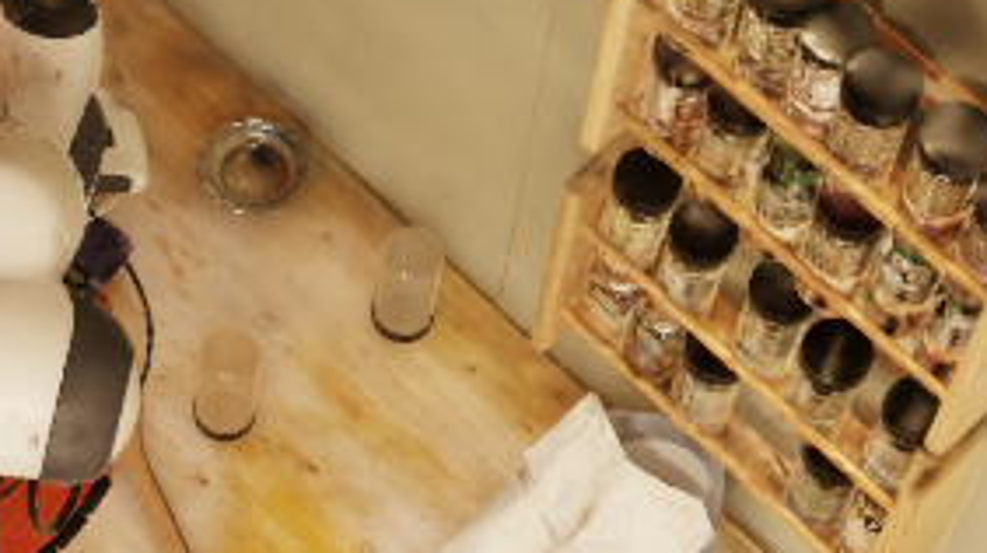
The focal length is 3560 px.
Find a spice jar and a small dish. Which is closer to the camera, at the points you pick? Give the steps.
Spice jar: pixel (876, 96), depth ≈ 213.8 cm
Small dish: pixel (257, 169), depth ≈ 289.0 cm
Depths: 213.8 < 289.0
Answer: spice jar
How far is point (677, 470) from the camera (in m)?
2.655
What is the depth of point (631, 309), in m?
2.568
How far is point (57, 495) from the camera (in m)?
2.723
